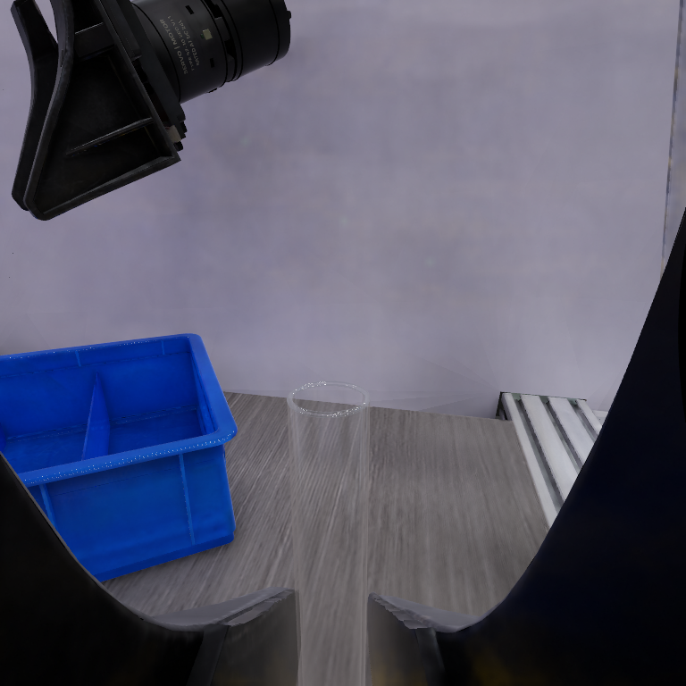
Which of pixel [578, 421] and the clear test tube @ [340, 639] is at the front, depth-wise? The clear test tube @ [340, 639].
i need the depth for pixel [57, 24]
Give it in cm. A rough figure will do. Approximately 21 centimetres.
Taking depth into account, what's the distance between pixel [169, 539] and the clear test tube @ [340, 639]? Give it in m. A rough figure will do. Approximately 0.23 metres.
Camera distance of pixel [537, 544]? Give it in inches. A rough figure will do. Approximately 12 inches.
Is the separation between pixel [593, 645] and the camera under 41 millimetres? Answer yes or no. Yes.
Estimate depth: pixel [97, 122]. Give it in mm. Approximately 236 millimetres.
